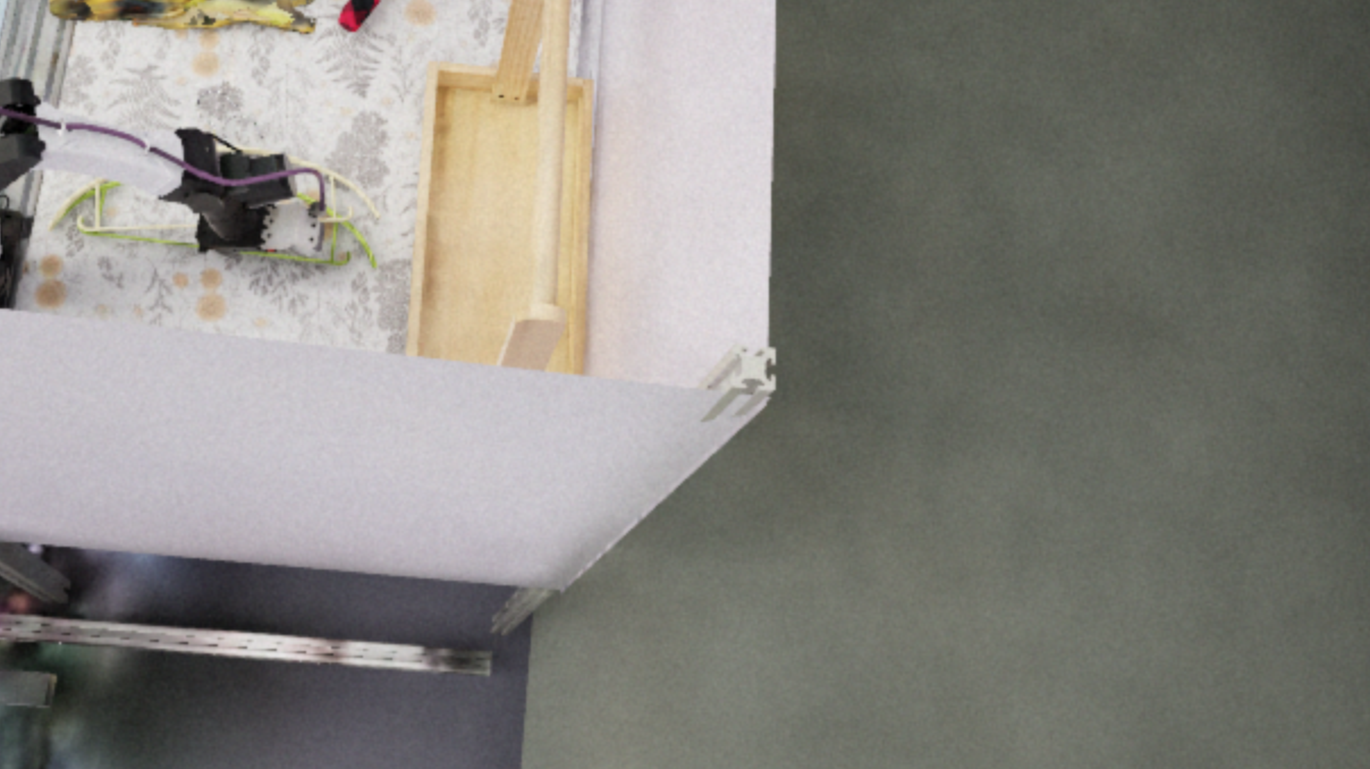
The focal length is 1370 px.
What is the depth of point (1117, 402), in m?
2.885
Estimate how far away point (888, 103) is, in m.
3.008
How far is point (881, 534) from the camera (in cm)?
270.3
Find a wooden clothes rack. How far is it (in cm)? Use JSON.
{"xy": [534, 246], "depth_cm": 131.6}
